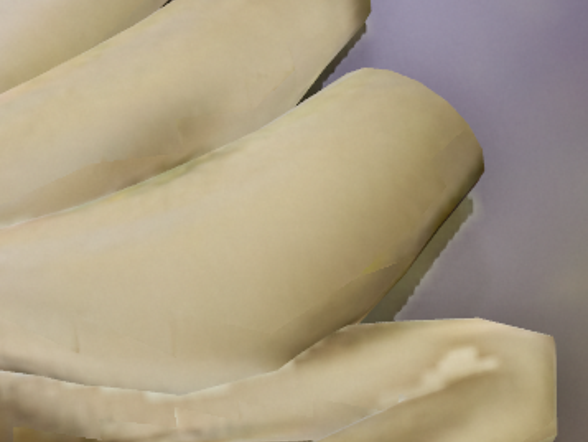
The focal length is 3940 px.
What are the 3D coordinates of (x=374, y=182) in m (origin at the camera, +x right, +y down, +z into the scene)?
(0.007, -0.004, 0.363)

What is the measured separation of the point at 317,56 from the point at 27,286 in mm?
47

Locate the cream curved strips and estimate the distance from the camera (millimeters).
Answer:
(81, 272), 350 millimeters

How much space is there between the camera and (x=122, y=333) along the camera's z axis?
1.147 ft

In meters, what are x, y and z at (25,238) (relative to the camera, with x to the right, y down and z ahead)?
(-0.024, 0.002, 0.356)

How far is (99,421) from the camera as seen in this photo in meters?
0.35

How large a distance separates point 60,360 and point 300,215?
0.084 feet

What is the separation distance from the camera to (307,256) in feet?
1.17

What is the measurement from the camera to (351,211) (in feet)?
1.18

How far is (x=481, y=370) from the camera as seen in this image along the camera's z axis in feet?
1.17

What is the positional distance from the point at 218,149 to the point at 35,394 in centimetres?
3.0

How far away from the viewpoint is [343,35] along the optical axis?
1.273ft

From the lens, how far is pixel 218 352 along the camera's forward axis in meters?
0.35

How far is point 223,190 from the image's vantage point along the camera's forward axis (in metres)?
0.36
